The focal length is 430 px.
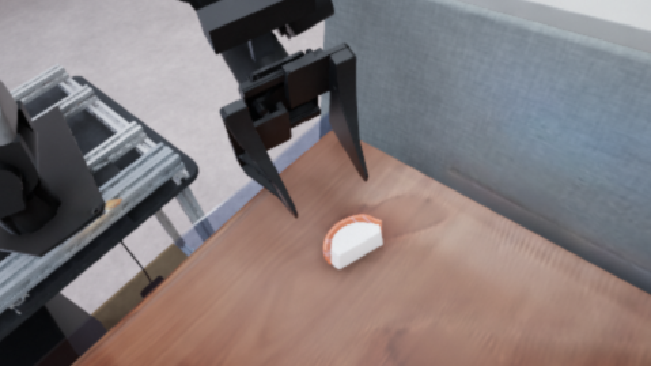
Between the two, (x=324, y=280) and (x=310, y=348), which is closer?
(x=310, y=348)

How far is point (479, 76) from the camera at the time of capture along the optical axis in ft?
1.394

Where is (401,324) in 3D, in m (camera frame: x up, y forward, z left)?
(-0.121, 0.374, -0.064)

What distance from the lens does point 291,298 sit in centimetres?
39.7

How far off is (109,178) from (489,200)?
0.448m

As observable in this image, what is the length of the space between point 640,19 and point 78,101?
2.425 feet

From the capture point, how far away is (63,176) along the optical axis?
0.487 meters

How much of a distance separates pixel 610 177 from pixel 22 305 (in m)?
0.581

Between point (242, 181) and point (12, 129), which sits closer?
point (12, 129)

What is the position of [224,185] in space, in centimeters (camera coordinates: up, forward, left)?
(-0.9, 138.9, 33.4)

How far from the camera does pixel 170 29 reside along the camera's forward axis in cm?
204.2

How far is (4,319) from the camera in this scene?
43.1cm

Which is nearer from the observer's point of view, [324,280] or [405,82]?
[324,280]

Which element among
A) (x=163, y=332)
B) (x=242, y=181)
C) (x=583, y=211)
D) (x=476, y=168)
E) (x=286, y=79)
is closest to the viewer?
(x=286, y=79)

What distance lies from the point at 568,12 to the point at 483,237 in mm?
342

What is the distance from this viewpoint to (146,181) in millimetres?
475

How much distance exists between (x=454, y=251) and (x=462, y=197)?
63mm

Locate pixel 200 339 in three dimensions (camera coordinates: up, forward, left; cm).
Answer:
(-14.0, 38.2, 11.3)

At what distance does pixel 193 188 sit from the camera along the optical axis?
1.396 meters

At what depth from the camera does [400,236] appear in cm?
42.7

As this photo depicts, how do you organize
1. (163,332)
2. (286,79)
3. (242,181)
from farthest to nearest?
(242,181), (163,332), (286,79)

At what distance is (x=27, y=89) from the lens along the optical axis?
0.618m

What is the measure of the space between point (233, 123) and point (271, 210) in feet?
0.479
